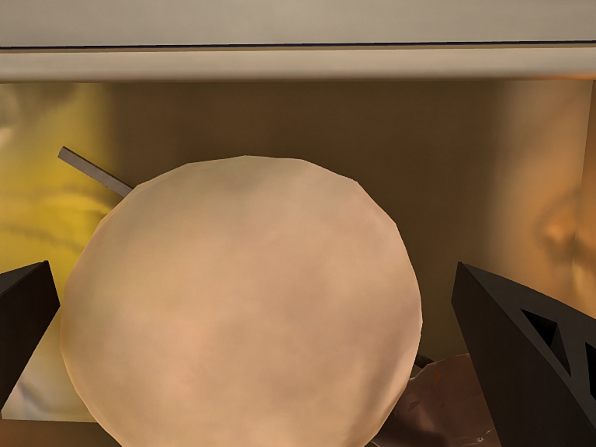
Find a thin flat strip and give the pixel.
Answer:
(74, 160)

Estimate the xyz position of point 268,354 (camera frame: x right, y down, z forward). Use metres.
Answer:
(-0.005, 0.021, 0.090)

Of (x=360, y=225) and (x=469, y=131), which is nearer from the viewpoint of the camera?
(x=360, y=225)

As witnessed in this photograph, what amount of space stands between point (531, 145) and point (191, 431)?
10.3 cm

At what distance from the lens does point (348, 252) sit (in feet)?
0.32

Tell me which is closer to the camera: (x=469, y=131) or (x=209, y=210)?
(x=209, y=210)

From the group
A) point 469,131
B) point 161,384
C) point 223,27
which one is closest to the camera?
point 223,27

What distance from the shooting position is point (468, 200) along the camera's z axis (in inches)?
5.70

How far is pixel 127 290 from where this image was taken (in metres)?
0.10

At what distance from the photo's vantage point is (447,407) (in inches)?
5.58

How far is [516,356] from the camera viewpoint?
0.09m

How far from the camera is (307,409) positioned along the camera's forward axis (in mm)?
93

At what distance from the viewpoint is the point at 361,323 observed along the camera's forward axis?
9.7cm

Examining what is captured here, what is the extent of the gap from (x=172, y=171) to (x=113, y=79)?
0.04m

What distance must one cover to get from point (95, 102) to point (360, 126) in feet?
0.22

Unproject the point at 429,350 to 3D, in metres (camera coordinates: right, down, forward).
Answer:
(0.036, 0.034, 0.155)

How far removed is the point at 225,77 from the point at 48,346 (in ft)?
0.31

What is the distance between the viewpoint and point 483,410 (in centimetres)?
14.1
